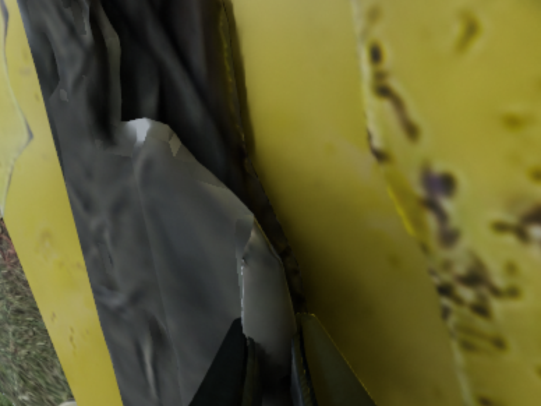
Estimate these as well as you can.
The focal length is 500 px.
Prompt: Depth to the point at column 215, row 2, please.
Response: 11.4 centimetres

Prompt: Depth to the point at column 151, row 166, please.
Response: 12.2 centimetres

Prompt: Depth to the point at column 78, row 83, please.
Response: 13.7 centimetres

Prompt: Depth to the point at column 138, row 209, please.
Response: 13.5 centimetres

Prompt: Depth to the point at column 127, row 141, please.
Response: 13.4 centimetres

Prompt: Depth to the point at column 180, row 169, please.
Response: 11.2 centimetres

